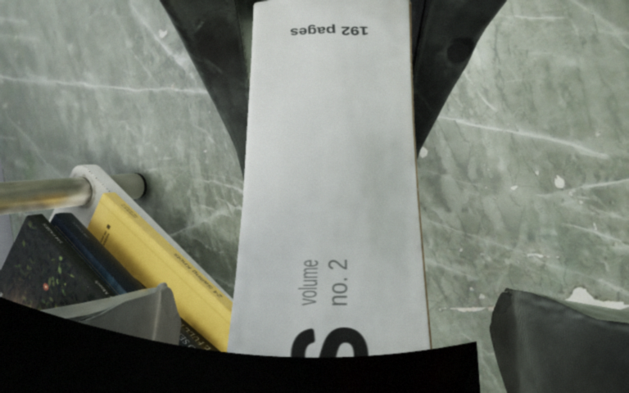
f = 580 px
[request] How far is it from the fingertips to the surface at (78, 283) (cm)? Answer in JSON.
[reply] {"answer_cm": 33.8}
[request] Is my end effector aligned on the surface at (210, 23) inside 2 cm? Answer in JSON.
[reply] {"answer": false}
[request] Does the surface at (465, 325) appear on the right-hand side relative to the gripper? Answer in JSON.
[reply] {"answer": true}
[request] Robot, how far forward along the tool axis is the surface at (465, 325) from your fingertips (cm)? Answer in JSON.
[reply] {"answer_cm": 18.5}
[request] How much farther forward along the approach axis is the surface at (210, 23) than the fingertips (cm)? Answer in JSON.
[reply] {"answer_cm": 6.4}
